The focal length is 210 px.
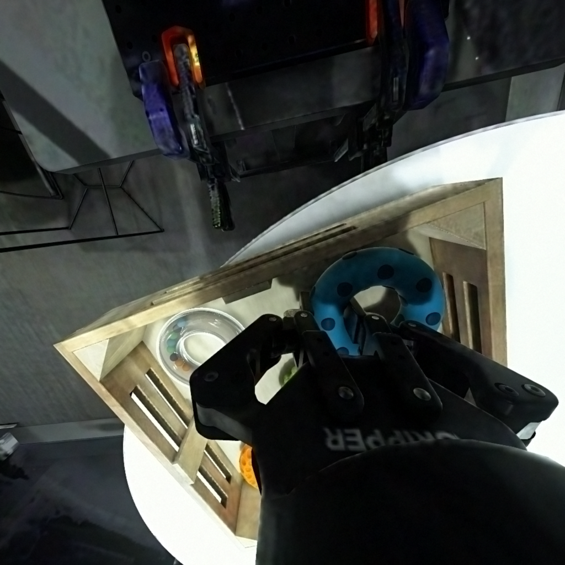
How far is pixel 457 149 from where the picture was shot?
0.146 metres

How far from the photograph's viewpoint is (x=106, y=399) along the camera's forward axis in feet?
0.520

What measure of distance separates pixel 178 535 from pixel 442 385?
47.6cm

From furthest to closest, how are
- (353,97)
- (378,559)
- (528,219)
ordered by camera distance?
1. (353,97)
2. (528,219)
3. (378,559)

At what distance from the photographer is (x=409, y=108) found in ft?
0.649

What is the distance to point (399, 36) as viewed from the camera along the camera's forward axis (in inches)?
6.81

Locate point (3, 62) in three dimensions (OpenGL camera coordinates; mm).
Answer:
(-291, 230, -221)

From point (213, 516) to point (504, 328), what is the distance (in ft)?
0.996

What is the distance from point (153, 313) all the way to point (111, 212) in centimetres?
108.4

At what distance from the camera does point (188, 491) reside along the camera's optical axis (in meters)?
0.198

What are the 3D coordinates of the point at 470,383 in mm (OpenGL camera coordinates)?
(80, -43, -90)

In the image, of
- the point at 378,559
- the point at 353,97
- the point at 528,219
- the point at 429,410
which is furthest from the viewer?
the point at 353,97

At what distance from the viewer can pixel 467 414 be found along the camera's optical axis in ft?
0.233

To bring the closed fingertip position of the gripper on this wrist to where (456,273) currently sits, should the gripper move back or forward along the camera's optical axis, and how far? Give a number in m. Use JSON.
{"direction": "back", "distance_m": 0.022}

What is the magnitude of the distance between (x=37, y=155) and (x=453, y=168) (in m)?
0.428

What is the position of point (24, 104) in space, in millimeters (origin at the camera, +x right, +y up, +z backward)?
(-284, 196, -233)

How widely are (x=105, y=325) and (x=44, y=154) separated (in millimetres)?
269

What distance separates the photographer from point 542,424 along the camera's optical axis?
239mm

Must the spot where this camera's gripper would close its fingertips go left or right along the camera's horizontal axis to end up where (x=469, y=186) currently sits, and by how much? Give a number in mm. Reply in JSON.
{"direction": "right", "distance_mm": 64}

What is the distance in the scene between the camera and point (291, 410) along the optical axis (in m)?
0.070

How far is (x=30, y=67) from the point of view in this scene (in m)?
0.221

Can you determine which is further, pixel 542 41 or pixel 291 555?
pixel 542 41

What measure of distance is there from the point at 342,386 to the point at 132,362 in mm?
190

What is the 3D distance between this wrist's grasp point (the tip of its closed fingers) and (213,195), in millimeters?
231

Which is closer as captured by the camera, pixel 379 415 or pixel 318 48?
pixel 379 415

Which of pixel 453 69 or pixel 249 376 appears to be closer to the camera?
pixel 249 376

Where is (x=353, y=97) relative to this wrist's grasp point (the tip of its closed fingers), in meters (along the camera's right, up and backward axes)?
(0.040, 0.207, -0.050)
